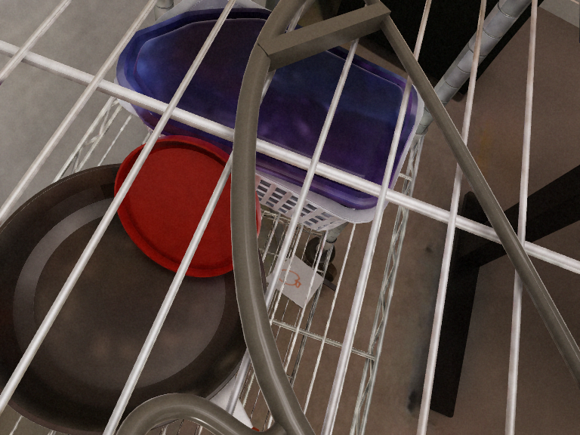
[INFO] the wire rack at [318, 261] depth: 0.474 meters
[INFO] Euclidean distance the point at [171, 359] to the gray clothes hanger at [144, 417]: 0.331 meters
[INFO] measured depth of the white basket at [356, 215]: 0.377 meters
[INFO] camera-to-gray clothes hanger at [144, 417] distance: 0.093 meters
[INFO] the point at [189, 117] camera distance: 0.163 meters
